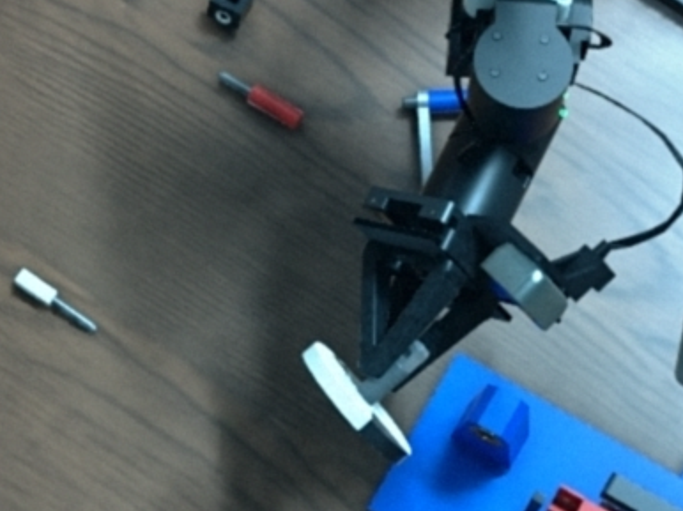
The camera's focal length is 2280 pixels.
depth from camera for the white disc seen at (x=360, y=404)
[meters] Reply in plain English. The white disc seen at (x=360, y=404) appears at a camera distance of 1.29 m.
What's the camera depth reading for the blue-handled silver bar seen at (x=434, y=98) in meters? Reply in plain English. From the lens, the blue-handled silver bar seen at (x=434, y=98) is about 1.54 m away.
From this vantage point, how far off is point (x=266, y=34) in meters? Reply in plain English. In this image, the depth of point (x=266, y=34) is roughly 1.56 m.
